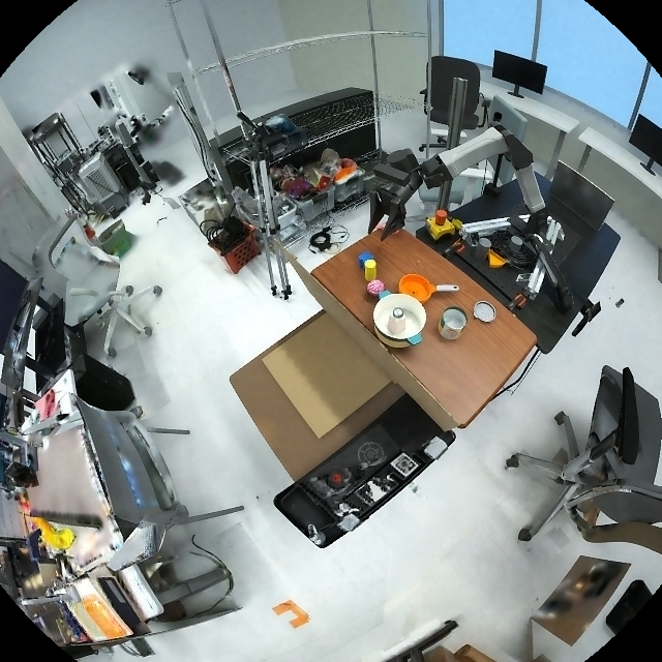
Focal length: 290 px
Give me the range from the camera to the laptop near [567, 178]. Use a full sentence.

From the viewpoint of this photo, the laptop near [567, 178] is 84.2 cm away.

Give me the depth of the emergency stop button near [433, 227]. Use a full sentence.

The emergency stop button near [433, 227] lies at roughly 86.4 cm from the camera.

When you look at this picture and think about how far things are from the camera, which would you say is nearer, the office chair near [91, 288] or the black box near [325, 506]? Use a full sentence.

The nearer to the camera, of the office chair near [91, 288] and the black box near [325, 506], is the black box.

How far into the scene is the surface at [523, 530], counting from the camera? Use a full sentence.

The distance from the camera to the surface at [523, 530] is 89.8 cm.

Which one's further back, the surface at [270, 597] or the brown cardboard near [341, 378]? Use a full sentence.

Of the two, the surface at [270, 597] and the brown cardboard near [341, 378], the farther is the surface at [270, 597].

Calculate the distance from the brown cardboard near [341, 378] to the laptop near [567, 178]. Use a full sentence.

As the crow flies, the brown cardboard near [341, 378] to the laptop near [567, 178] is 130.7 cm.

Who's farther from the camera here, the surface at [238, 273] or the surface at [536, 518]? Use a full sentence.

For the surface at [238, 273] versus the surface at [536, 518], the deeper object is the surface at [238, 273].

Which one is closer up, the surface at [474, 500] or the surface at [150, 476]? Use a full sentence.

When the surface at [474, 500] and the surface at [150, 476] are compared by distance to the camera, the closer is the surface at [150, 476].

